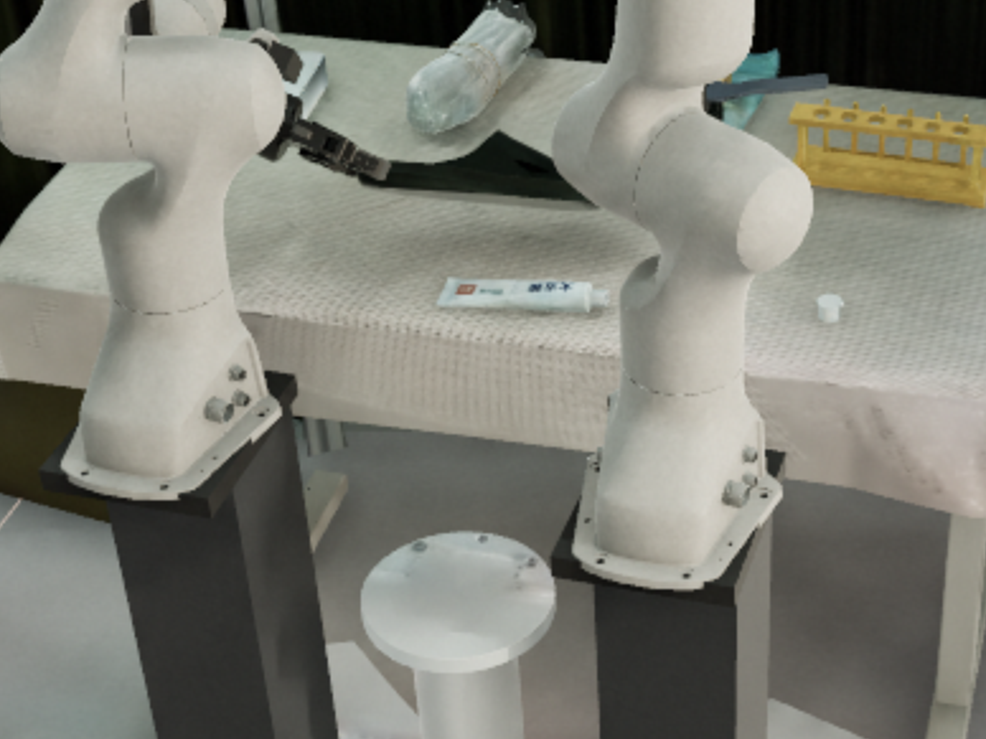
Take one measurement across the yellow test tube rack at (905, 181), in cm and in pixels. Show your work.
Real size ≈ 21.0 cm
Edges: (798, 138), (980, 162)
Apparent size = sqrt((980 - 798)^2 + (162 - 138)^2) = 184 px
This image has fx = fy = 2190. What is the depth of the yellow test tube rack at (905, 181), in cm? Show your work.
Distance from the camera = focal length * real size / apparent size = 2190 * 21.0 / 184 = 249.9 cm
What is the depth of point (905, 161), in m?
2.55
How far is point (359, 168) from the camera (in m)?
2.32
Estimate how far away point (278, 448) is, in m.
2.20
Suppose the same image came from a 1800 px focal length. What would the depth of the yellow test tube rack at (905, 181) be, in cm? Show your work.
Distance from the camera = focal length * real size / apparent size = 1800 * 21.0 / 184 = 205.4 cm
